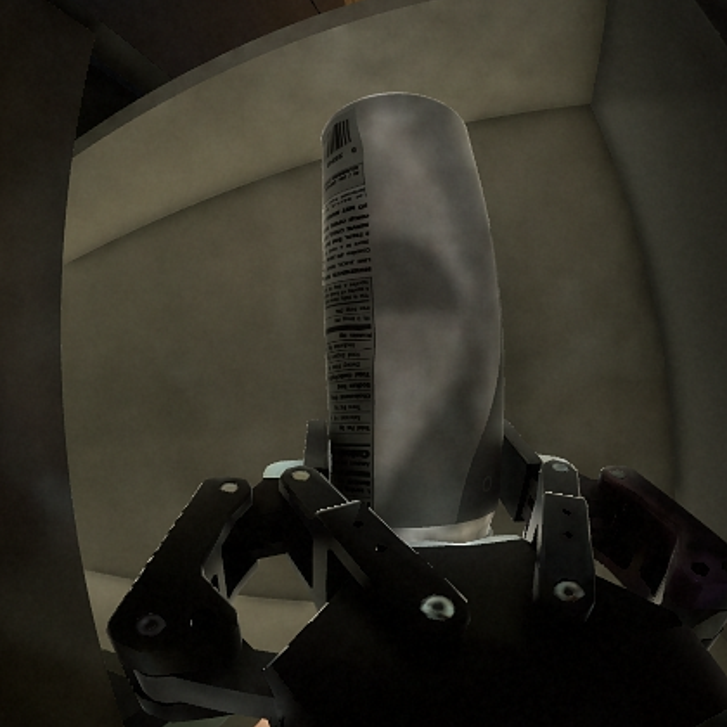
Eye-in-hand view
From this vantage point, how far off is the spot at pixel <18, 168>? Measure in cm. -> 10.9
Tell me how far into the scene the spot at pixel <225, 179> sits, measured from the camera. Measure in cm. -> 24.3
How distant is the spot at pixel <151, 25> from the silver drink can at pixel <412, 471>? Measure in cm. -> 24.9
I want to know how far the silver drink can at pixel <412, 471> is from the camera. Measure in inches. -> 5.1
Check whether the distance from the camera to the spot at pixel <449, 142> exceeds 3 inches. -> yes
